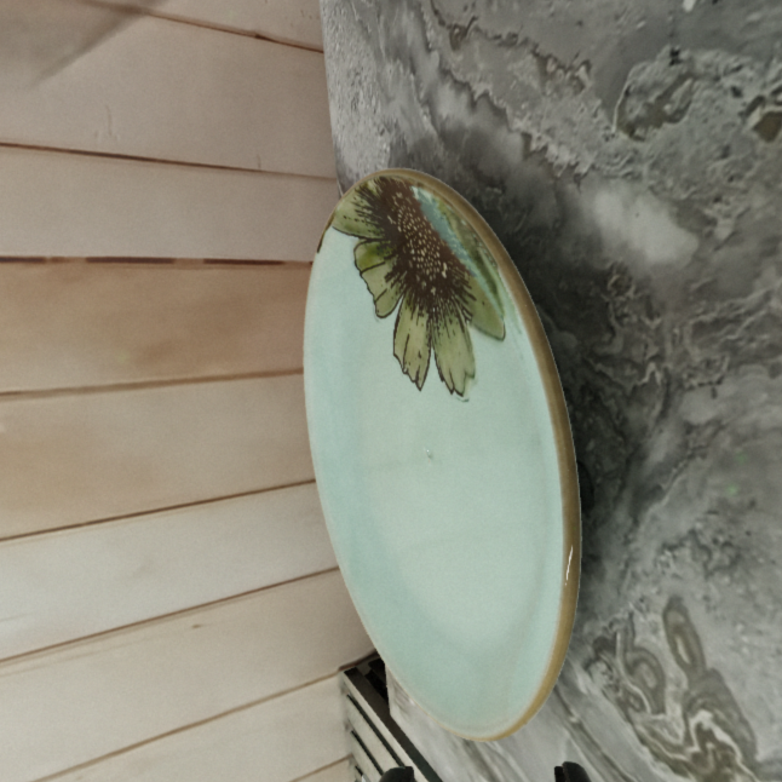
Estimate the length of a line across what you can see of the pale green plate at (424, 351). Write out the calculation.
Actual size ≈ 18.3 cm
Opposite edges: (391, 168), (495, 740)
Apparent size = √((495 - 391)² + (740 - 168)²) = 581 px
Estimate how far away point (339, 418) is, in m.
0.289
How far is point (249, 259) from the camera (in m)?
0.342
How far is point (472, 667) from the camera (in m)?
0.213
